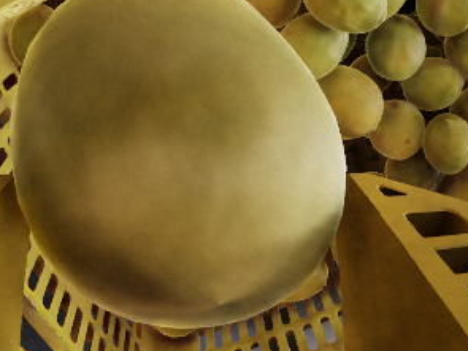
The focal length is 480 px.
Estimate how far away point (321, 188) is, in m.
0.072
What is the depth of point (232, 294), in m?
0.073
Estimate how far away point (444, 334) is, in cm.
4.7
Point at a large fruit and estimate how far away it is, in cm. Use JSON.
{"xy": [140, 119], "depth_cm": 6.8}
